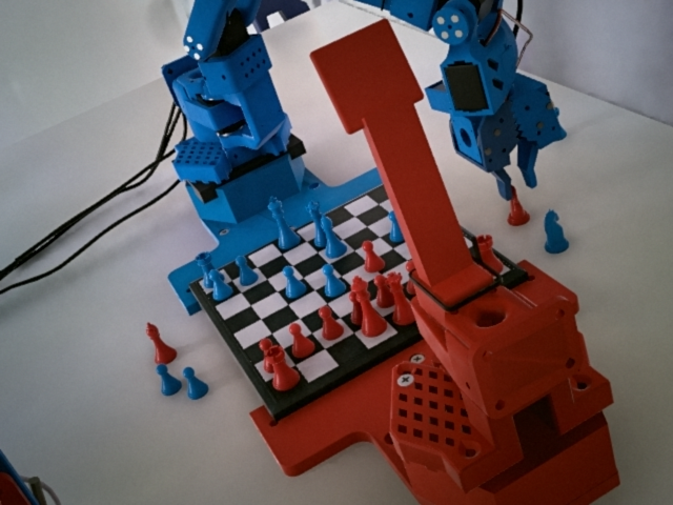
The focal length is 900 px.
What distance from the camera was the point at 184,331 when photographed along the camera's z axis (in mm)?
674

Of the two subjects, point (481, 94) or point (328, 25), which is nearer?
point (481, 94)

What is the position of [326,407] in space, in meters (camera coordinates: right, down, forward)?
(-0.006, 0.094, 0.543)

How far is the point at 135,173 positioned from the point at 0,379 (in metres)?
0.316

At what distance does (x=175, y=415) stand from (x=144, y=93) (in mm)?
655

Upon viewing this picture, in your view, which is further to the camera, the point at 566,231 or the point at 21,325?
the point at 21,325

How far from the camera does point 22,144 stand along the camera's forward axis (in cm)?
113.3

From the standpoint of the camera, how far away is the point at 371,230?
2.228 feet

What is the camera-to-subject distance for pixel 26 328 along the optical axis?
2.458 ft

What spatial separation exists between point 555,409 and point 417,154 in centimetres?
13.4

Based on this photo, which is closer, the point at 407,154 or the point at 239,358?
the point at 407,154

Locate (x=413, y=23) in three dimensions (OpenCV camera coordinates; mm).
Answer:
(50, -148, 581)

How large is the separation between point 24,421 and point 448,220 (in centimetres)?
38.2

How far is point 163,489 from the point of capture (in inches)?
21.29

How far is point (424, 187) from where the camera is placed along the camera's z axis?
407 mm

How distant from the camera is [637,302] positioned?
0.550 meters

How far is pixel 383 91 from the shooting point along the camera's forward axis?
0.397 metres
